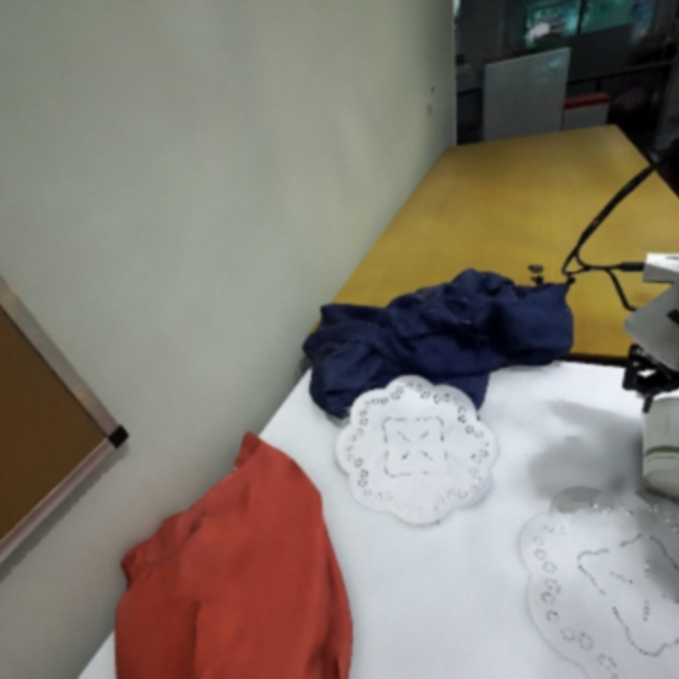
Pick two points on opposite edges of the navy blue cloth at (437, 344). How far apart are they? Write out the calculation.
Actual size ≈ 49.9 cm
Edges: (311, 361), (573, 326)
Size in pixels = sqrt((573 - 311)^2 + (361 - 326)^2) = 264 px
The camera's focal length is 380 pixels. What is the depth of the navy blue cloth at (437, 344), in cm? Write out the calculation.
Distance from the camera = focal length * actual size / size in pixels = 380 * 49.9 / 264 = 71.8 cm
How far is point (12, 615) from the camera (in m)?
0.404
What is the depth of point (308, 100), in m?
0.886
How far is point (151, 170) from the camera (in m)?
0.522
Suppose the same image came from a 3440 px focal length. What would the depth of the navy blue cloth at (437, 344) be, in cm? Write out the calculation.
Distance from the camera = focal length * actual size / size in pixels = 3440 * 49.9 / 264 = 650.2 cm
